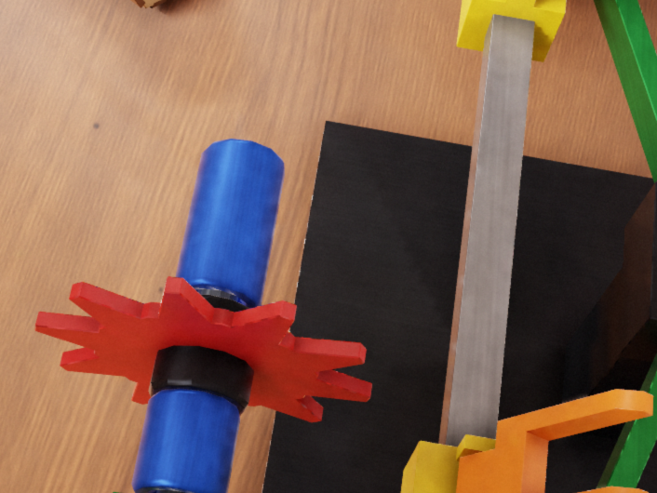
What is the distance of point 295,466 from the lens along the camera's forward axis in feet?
1.399

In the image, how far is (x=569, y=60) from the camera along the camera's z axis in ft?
1.746

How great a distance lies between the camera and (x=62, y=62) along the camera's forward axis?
0.509m

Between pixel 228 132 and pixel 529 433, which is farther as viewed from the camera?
pixel 228 132

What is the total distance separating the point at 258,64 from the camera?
20.36 inches

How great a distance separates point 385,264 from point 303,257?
0.028 m

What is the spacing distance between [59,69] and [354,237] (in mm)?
135

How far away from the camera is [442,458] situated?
0.314 m

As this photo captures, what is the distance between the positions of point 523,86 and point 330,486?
142mm

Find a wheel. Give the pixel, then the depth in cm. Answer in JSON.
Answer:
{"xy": [226, 335], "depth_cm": 31.2}

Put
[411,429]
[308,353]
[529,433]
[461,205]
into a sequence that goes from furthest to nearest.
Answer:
[461,205] → [411,429] → [308,353] → [529,433]

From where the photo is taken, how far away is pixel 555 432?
291mm

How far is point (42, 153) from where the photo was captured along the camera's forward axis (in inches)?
19.36

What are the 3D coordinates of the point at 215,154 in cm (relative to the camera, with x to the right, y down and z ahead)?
(-2.9, -2.4, 34.8)

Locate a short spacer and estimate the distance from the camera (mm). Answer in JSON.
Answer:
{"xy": [172, 459], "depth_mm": 310}

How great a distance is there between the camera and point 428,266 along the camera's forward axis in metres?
0.461

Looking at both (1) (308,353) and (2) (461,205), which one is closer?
(1) (308,353)

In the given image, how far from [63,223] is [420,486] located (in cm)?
21.5

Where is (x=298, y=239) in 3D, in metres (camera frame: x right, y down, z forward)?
(-0.011, -0.003, 0.487)
